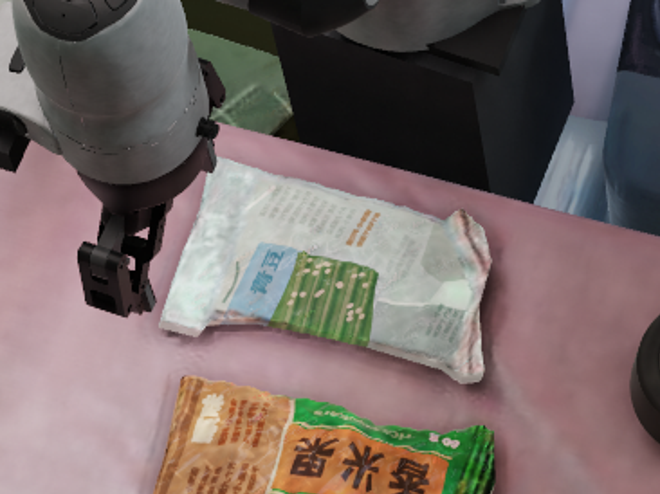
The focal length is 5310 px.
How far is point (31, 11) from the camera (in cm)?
272.0
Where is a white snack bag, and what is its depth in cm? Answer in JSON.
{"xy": [294, 244], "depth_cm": 332.5}
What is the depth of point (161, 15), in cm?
273.7
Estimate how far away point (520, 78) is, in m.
3.533
